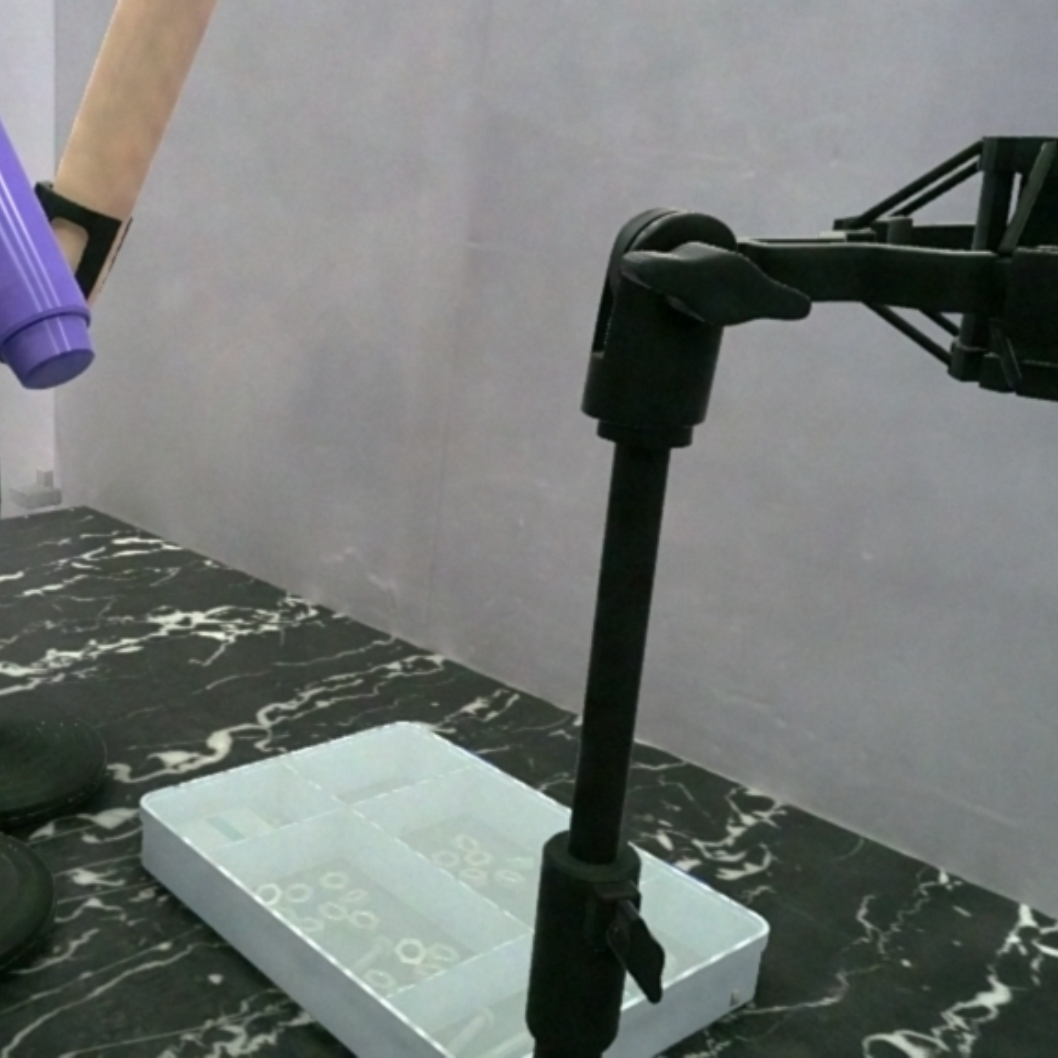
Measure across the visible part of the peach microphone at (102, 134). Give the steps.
True size ≈ 3.3 cm
Endpoints: (73, 123), (155, 156)
Size in pixels = sqrt((155 - 73)^2 + (156 - 123)^2) = 88 px
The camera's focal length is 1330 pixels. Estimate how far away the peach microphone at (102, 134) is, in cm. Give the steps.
Depth = focal length * true size / size in pixels = 1330 * 3.3 / 88 = 49.9 cm
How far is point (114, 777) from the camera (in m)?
0.604
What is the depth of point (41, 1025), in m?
0.435
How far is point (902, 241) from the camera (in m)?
0.261
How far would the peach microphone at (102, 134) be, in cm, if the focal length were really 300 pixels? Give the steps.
Depth = focal length * true size / size in pixels = 300 * 3.3 / 88 = 11.2 cm
